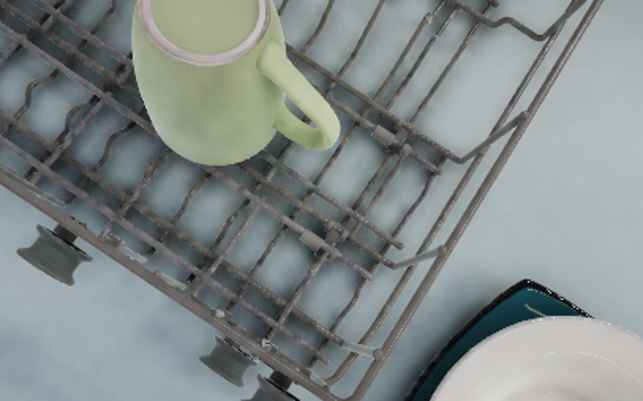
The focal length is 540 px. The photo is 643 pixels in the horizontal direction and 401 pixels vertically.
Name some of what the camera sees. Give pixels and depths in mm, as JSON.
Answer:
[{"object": "yellow-green mug", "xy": [196, 101], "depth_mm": 254}, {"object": "grey wire dish rack", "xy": [52, 247], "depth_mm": 239}]

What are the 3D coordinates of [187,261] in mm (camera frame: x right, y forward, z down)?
(-82, 330, 37)

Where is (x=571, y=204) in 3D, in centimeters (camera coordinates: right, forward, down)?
(17.0, 36.6, 0.3)

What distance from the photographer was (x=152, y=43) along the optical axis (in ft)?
0.777

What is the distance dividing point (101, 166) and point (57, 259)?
0.110 meters

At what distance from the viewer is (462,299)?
34.3 cm

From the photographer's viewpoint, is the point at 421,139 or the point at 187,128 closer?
the point at 187,128

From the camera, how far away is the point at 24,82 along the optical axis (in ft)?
1.128

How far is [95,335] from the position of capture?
0.314 metres

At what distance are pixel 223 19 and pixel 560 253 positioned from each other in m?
0.260

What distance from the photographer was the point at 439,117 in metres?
0.370

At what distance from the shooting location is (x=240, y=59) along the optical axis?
24.0 centimetres

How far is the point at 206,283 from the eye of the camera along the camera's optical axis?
1.076 feet

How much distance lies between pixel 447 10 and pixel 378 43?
2.32 inches

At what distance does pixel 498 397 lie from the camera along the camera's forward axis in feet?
1.005

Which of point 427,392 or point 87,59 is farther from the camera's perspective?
point 87,59

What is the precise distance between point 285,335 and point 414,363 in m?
0.084

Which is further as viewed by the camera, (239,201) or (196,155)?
(239,201)
